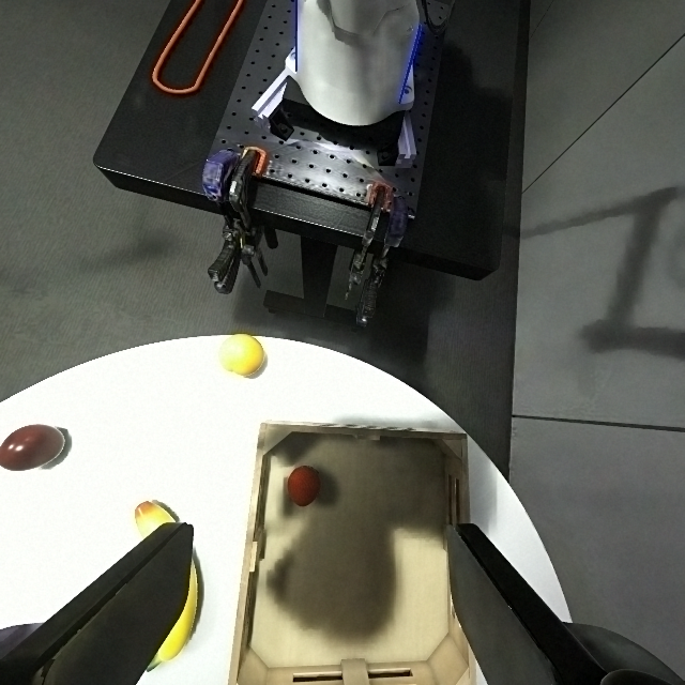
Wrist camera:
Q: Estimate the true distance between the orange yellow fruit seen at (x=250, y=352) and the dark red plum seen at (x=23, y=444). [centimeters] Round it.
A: 27
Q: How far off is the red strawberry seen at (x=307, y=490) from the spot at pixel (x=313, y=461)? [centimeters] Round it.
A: 5
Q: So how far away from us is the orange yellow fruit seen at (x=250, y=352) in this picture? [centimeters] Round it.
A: 36
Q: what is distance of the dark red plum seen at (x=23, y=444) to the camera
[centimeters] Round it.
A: 31
